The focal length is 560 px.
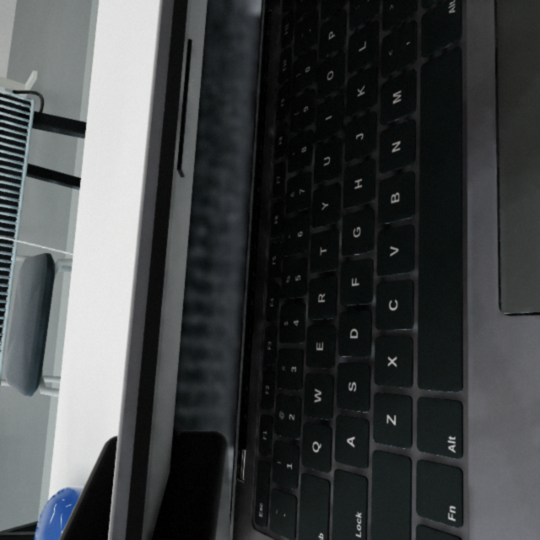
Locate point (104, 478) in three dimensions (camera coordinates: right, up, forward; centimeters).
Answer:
(-2.0, -2.6, 6.8)

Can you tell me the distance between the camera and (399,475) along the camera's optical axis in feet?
0.58

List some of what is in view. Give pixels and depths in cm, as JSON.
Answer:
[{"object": "chair", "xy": [40, 291], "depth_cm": 188.7}]

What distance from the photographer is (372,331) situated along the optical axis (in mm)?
197

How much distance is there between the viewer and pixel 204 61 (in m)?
0.08

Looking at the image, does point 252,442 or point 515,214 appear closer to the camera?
point 515,214

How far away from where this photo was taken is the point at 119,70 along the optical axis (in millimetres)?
514

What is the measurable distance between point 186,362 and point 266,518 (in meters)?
0.17

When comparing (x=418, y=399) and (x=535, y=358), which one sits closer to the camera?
(x=535, y=358)

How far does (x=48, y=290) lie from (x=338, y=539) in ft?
6.10

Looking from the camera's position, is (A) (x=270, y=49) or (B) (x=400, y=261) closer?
(B) (x=400, y=261)

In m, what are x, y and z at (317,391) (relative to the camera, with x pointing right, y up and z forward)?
(0.018, -0.047, 0.214)

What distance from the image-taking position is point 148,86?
1.460ft

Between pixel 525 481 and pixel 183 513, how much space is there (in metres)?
0.12

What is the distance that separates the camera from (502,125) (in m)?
0.17

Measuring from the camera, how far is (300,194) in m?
0.24

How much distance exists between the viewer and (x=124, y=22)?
1.712 ft

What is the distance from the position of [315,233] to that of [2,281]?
1217 mm
